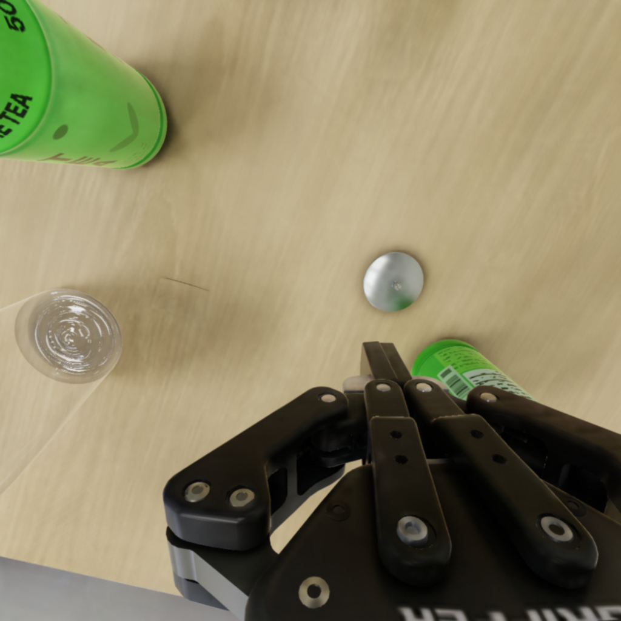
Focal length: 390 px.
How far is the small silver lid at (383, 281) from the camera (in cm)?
32.0
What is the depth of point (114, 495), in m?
0.383
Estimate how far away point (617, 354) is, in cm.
36.5
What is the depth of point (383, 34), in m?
0.275
